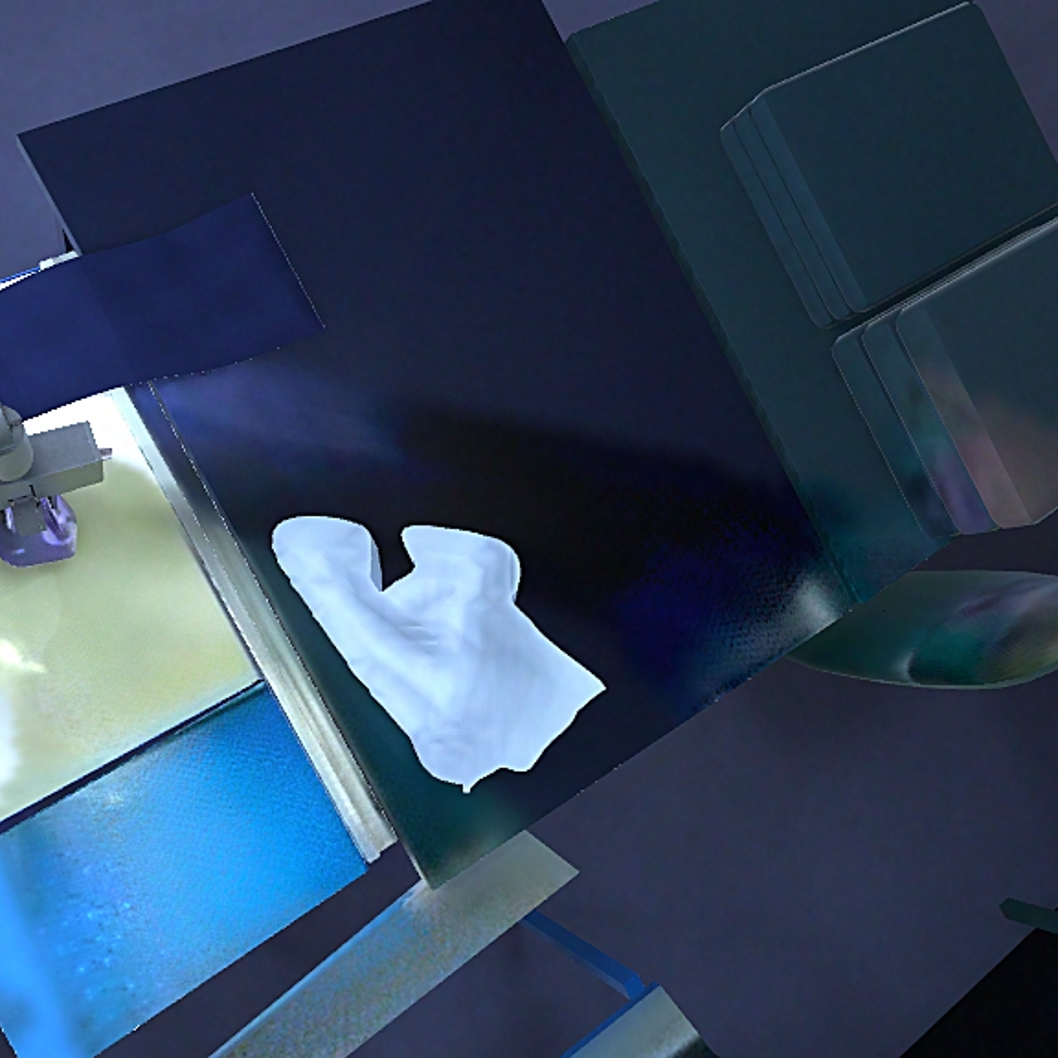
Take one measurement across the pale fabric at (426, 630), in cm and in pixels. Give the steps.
Real size ≈ 25.4 cm
Opposite edges: (358, 678), (519, 566)
Size in the image = √((519 − 358)² + (678 − 566)²) = 196 px
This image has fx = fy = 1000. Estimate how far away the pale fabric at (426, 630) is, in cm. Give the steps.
Distance = focal length × real size ÷ size in the image = 1000 × 25.4 ÷ 196 = 129.6 cm
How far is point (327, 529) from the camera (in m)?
1.283
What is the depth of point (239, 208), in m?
1.302
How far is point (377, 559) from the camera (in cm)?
130.3
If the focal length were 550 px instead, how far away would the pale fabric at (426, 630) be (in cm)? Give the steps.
Distance = focal length × real size ÷ size in the image = 550 × 25.4 ÷ 196 = 71.3 cm
